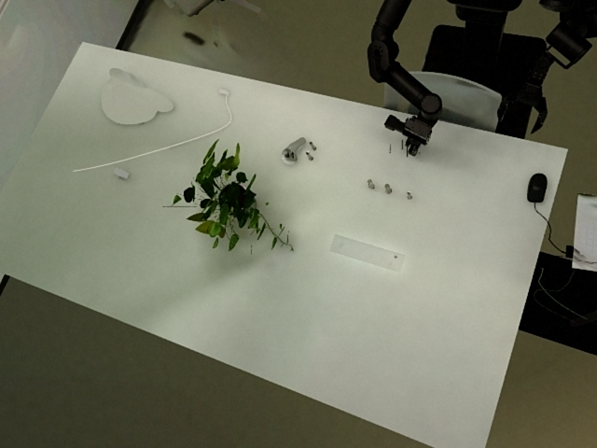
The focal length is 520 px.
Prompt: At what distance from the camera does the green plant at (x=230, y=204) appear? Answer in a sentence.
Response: The green plant at (x=230, y=204) sits 2.11 m from the camera.

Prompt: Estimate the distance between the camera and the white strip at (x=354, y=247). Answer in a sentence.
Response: The white strip at (x=354, y=247) sits 2.07 m from the camera.

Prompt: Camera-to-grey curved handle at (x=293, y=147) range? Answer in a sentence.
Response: The z-distance from the camera to the grey curved handle at (x=293, y=147) is 2.19 m.

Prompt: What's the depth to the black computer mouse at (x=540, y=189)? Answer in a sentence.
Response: In this image, the depth of the black computer mouse at (x=540, y=189) is roughly 1.91 m.

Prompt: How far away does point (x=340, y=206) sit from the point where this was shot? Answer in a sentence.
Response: Measured from the camera, point (x=340, y=206) is 2.13 m away.

